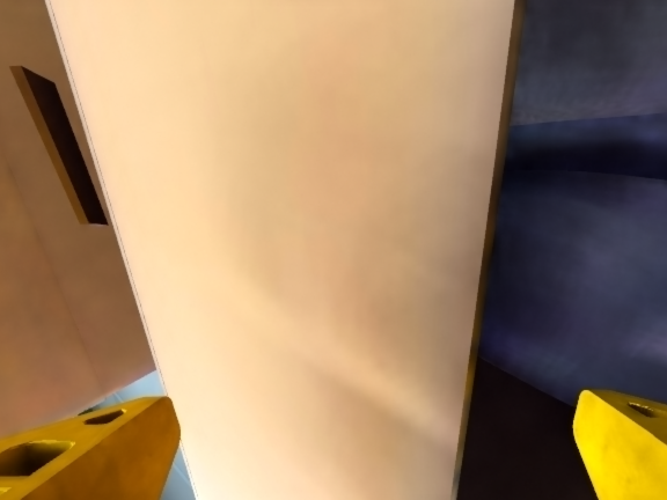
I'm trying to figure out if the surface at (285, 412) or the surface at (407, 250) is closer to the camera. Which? surface at (407, 250)
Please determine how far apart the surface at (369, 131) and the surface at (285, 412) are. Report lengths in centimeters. 11.1
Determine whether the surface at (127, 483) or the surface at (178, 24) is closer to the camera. surface at (127, 483)
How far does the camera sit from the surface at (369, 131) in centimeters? 7.4
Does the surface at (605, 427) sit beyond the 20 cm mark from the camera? no
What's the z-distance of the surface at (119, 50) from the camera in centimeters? 13.6
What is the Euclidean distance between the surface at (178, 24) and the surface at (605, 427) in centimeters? 14.0
